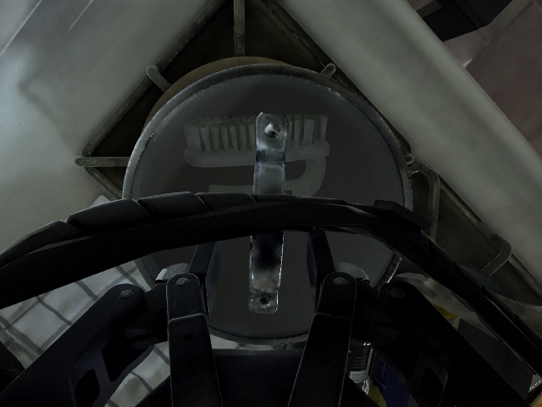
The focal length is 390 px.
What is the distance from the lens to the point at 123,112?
33.9 cm

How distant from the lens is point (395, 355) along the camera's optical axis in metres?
0.136

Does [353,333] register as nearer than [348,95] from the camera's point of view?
Yes

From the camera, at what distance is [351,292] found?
0.132m

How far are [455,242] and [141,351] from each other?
338 millimetres

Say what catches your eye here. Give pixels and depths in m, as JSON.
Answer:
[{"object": "stove grate", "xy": [186, 35], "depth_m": 0.323}]

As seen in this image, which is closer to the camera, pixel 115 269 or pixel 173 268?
pixel 173 268

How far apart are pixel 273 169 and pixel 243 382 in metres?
0.108

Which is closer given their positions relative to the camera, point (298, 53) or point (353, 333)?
point (353, 333)

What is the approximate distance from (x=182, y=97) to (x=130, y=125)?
163mm

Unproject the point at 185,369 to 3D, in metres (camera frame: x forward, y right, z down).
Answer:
(0.101, -0.022, 0.043)

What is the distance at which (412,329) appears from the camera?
0.120m

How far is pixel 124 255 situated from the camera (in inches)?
3.89

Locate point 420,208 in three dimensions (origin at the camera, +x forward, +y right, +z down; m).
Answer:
(0.378, 0.146, 0.005)

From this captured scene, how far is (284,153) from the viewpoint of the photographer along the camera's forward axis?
0.663ft

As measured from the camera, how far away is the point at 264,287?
0.199 m

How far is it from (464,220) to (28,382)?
365 millimetres

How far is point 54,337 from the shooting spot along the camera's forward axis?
38.3 cm
